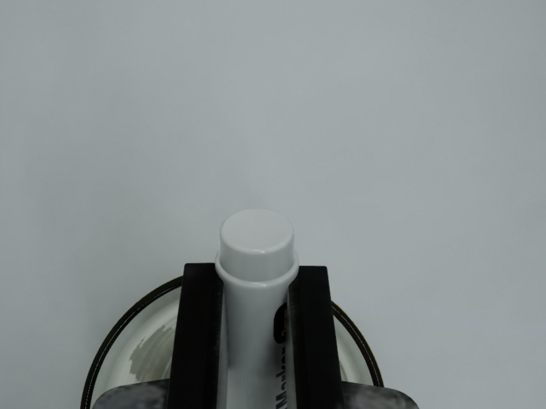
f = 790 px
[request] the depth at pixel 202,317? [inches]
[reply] 5.0 in
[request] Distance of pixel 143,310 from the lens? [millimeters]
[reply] 254 mm
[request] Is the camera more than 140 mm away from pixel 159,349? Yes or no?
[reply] Yes
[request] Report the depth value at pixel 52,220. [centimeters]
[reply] 34.6 cm
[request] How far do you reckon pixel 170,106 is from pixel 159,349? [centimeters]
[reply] 10.9 cm
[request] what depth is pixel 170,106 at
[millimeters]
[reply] 357 mm
